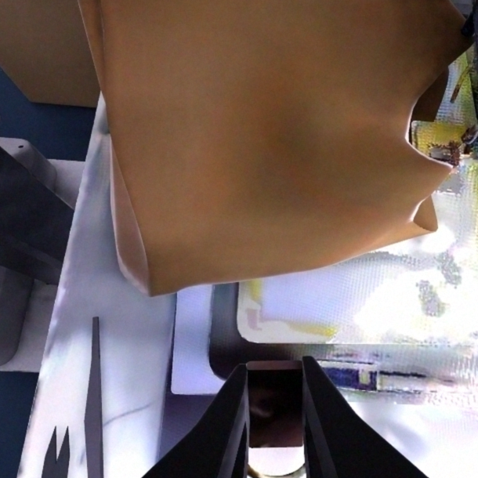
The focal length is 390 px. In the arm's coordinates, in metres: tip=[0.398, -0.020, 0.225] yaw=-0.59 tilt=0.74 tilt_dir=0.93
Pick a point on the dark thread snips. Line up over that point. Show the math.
Dark thread snips: pixel (56, 466)
Going straight down, the gripper lands at: (263, 369)
Gap right in the image ≈ -0.143 m
Gap up in the image ≈ -0.061 m
Image right, in the arm's axes = (cos(yaw), sin(yaw)) = (cos(-0.59), sin(-0.59)) = (0.831, -0.556)
Image up, in the arm's axes = (-sin(yaw), cos(yaw)) = (0.556, 0.831)
Move = gap right × image right + gap up × image up = -0.143 × (0.831, -0.556) + (-0.061) × (0.556, 0.831) = (-0.153, 0.029) m
Target = tip + move = (0.398, -0.020) + (-0.153, 0.029) = (0.245, 0.009) m
Distance to move = √((-0.153)² + 0.029²) = 0.156 m
Lined up already (within 0.02 m)? 0.156 ≥ 0.02, so no
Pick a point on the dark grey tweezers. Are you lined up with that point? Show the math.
Dark grey tweezers: pixel (94, 411)
Going straight down, the gripper lands at: (263, 369)
Gap right in the image ≈ -0.122 m
Gap up in the image ≈ -0.026 m
Image right, in the arm's axes = (cos(yaw), sin(yaw)) = (cos(-0.59), sin(-0.59)) = (0.831, -0.556)
Image up, in the arm's axes = (-sin(yaw), cos(yaw)) = (0.556, 0.831)
Move = gap right × image right + gap up × image up = -0.122 × (0.831, -0.556) + (-0.026) × (0.556, 0.831) = (-0.116, 0.046) m
Target = tip + move = (0.398, -0.020) + (-0.116, 0.046) = (0.282, 0.026) m
Distance to move = √((-0.116)² + 0.046²) = 0.125 m
Lined up (within 0.02 m)? 0.125 ≥ 0.02, so no
